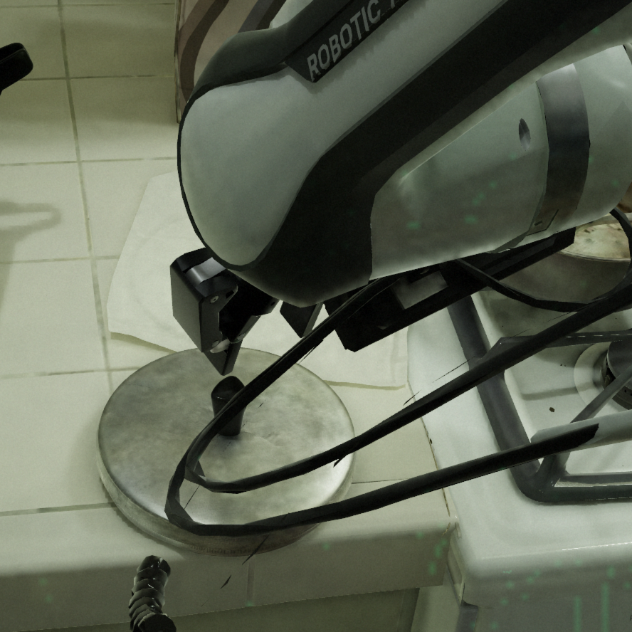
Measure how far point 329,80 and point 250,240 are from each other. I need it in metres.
Estimated: 0.072m.
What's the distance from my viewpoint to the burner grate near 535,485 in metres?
It's about 0.925m away.
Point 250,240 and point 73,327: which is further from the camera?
Point 73,327 is further away.
